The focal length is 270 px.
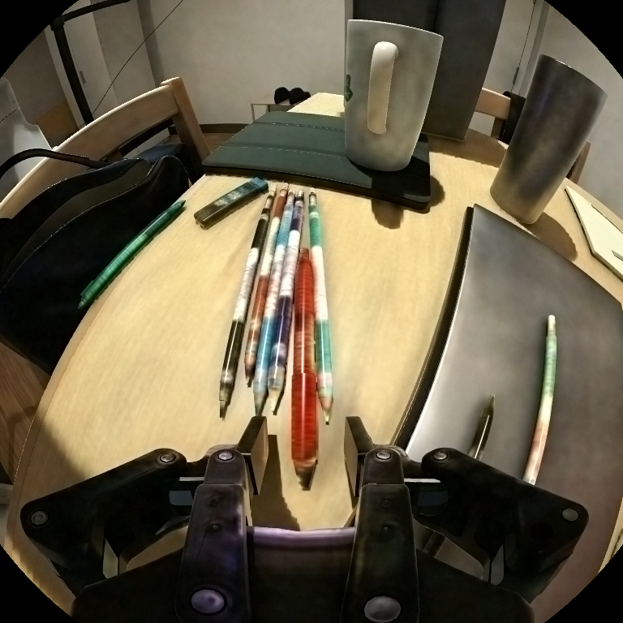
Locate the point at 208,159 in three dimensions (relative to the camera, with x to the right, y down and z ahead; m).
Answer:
(-0.119, -0.177, 0.261)

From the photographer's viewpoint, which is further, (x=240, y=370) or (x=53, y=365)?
(x=53, y=365)

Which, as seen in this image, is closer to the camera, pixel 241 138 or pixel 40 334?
pixel 40 334

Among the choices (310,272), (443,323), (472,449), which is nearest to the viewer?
(472,449)

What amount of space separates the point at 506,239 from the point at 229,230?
9.51 inches

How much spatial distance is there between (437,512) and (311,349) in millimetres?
105

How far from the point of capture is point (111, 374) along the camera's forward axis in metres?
0.148

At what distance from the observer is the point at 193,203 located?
9.29 inches

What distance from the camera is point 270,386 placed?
0.141 meters

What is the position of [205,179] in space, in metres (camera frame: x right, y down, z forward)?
(-0.119, -0.148, 0.259)

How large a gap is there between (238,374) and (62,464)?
0.526 ft

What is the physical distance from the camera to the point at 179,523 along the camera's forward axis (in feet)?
0.202

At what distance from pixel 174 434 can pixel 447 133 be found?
0.506 m

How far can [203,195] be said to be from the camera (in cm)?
24.2

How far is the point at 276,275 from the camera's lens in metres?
0.178

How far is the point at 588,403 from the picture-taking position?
0.364 feet

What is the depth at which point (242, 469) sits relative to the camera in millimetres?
70
